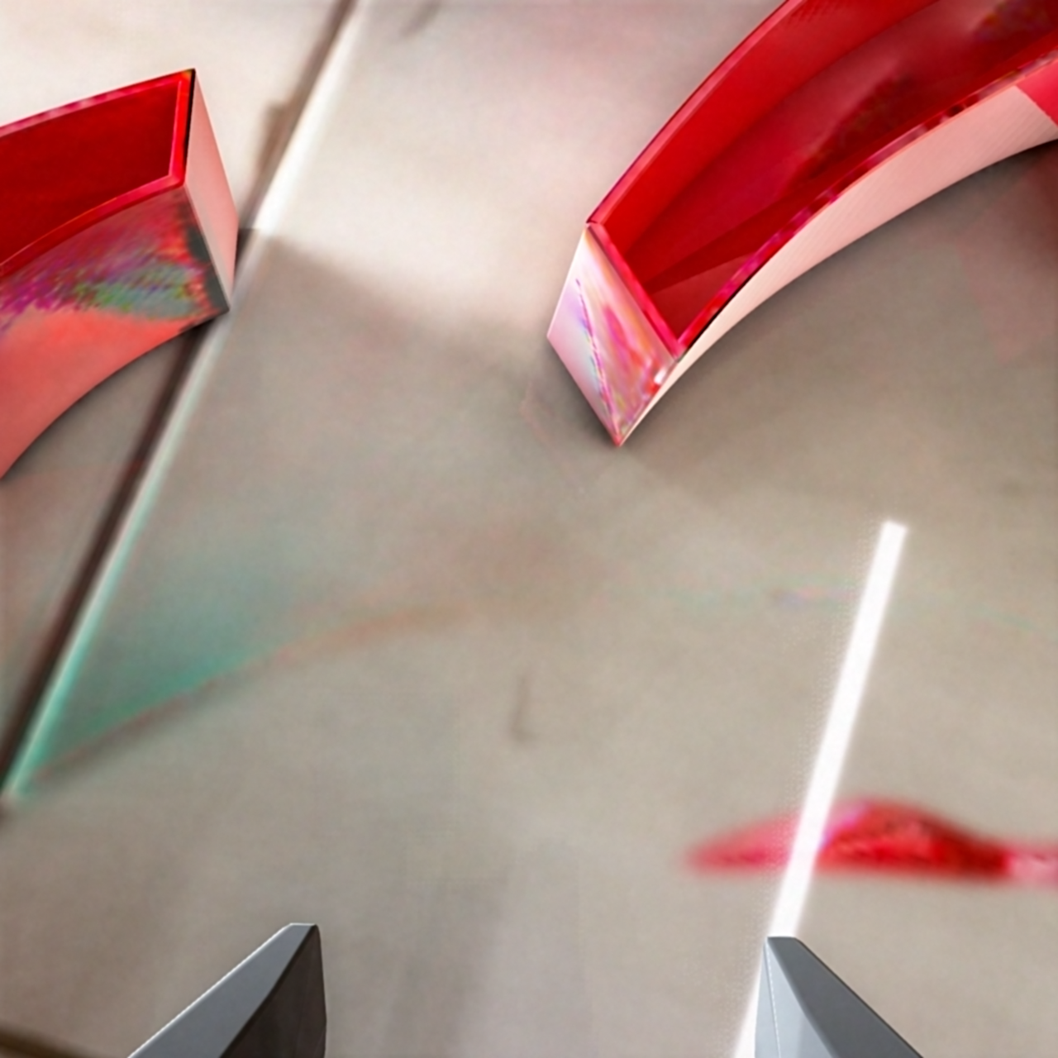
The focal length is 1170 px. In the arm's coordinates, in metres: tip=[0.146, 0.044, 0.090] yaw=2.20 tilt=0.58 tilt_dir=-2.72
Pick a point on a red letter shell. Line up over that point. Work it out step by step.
Red letter shell: pixel (840, 139)
Where the gripper would land: (488, 902)
Offset right in the image ≈ 0.058 m
Offset up in the image ≈ 0.129 m
Image right, in the arm's axes = (cos(yaw), sin(yaw)) = (cos(2.20), sin(2.20)) = (-0.589, 0.808)
Image up, in the arm's axes = (-sin(yaw), cos(yaw)) = (-0.808, -0.589)
Move = offset right × image right + offset up × image up = 0.058 × (-0.589, 0.808) + 0.129 × (-0.808, -0.589) = (-0.138, -0.029) m
Goal = tip + move = (0.146, 0.044) + (-0.138, -0.029) = (0.008, 0.015) m
Length of the move = √((-0.138)² + (-0.029)²) = 0.141 m
Lined up before the move (within 0.02 m)? 0.141 ≥ 0.02, so no
